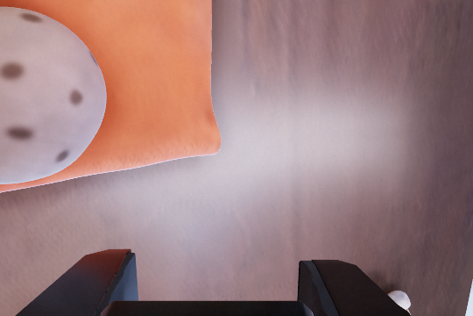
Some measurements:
Question: What's the offset between my fingertips and the point at (x=362, y=59), per axis of my own frame?
Answer: That's 7.0 cm right, 5.9 cm up and 11.1 cm forward.

Question: To point the jaws dead-on at the point at (x=469, y=112), how much should they move horizontally and vertically in the end effector's frame?
Answer: Move 15.0 cm right and 2.4 cm up to align with the point at (x=469, y=112).

Question: How far must the arm move sideways so the gripper is aligned with the point at (x=192, y=213)?
Answer: Something like 1.5 cm left.

Question: The point at (x=469, y=112): still ahead of the fingertips after they advance 9.3 cm in the direction they face? Return a boolean.
Answer: True

